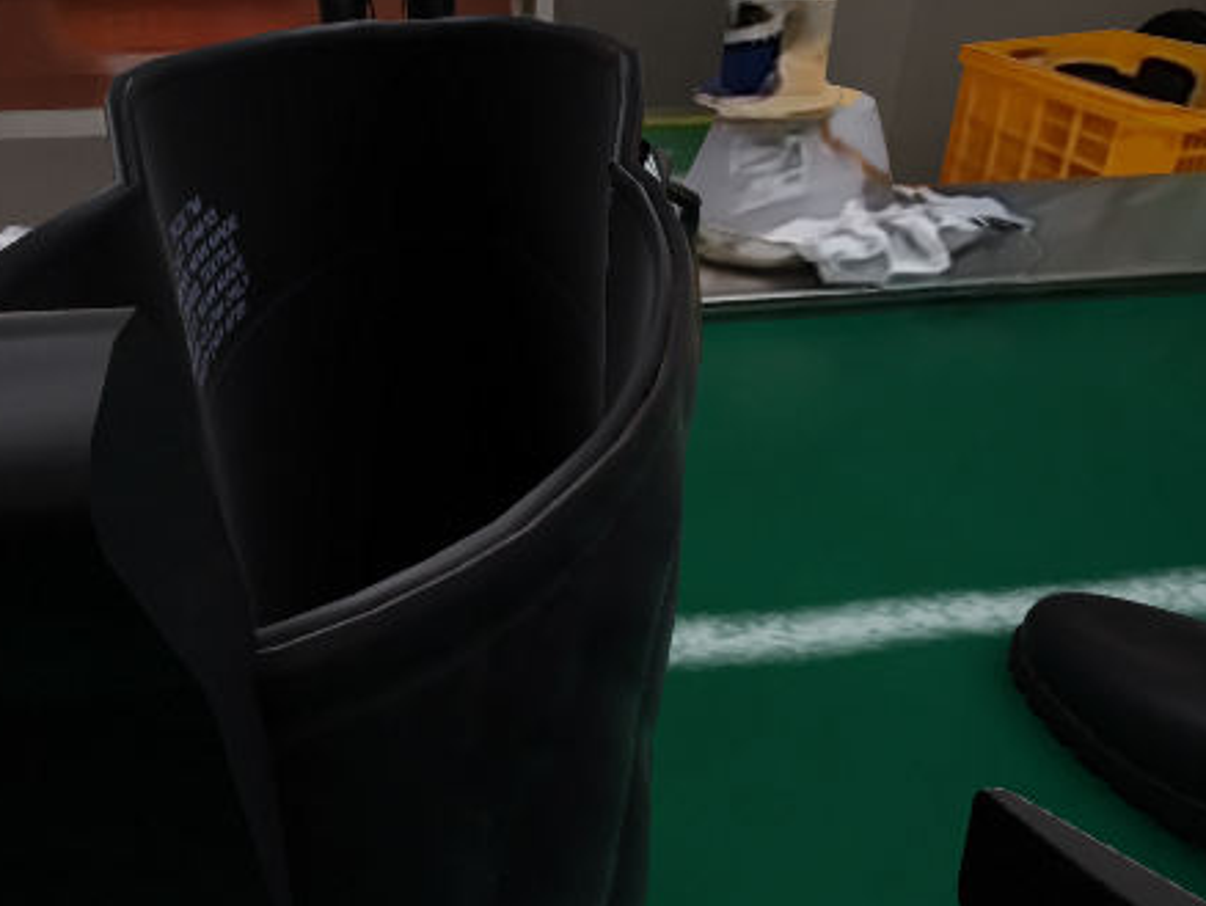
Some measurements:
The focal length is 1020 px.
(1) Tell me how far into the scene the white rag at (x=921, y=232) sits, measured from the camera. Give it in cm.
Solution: Around 81.9 centimetres
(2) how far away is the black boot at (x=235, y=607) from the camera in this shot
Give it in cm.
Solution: Around 3.3 centimetres
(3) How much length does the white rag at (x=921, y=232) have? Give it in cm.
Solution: Around 18.0 centimetres
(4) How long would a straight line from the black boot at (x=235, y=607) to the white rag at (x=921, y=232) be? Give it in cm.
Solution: Around 87.3 centimetres
